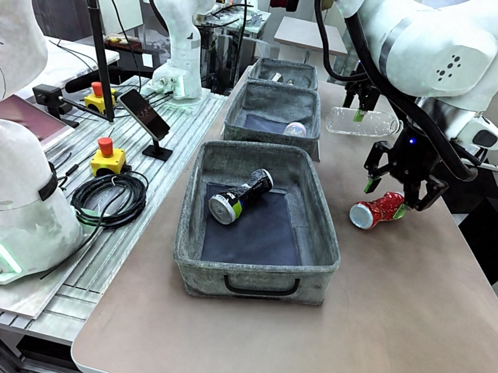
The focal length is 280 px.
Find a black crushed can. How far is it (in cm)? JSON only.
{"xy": [246, 194], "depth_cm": 50.4}
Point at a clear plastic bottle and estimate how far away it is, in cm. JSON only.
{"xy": [373, 123], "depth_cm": 82.5}
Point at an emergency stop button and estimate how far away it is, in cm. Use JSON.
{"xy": [116, 164], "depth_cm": 73.1}
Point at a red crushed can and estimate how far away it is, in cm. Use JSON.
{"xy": [377, 213], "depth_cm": 52.2}
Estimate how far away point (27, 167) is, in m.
0.407
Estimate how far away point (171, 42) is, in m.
1.035
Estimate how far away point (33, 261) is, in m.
0.486
